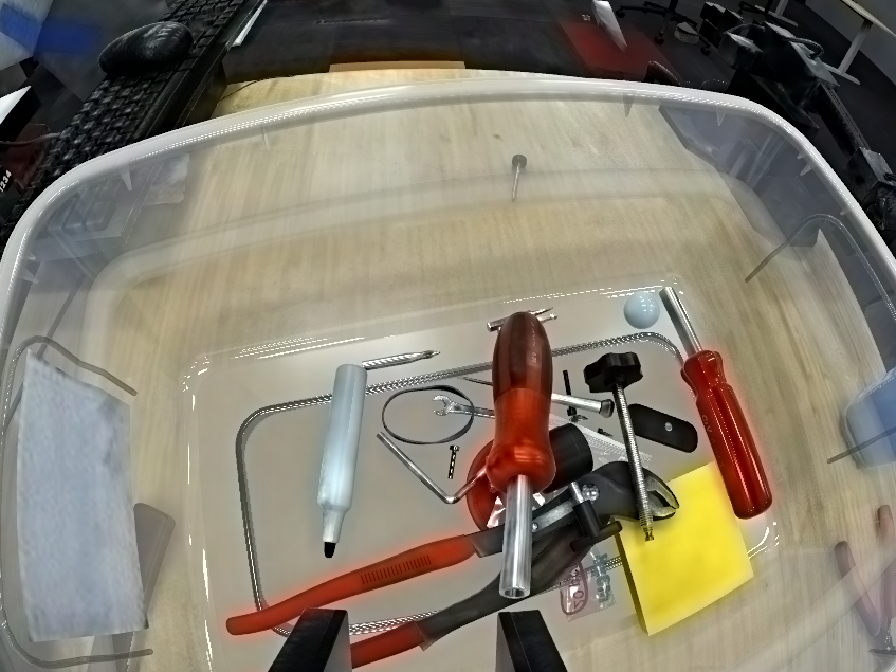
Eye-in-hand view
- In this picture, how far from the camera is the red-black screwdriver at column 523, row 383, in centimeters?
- 20.7 cm.
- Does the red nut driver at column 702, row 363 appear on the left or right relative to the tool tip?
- Right.
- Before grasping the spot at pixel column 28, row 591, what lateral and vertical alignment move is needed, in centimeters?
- Left 12.6 cm and down 2.2 cm.
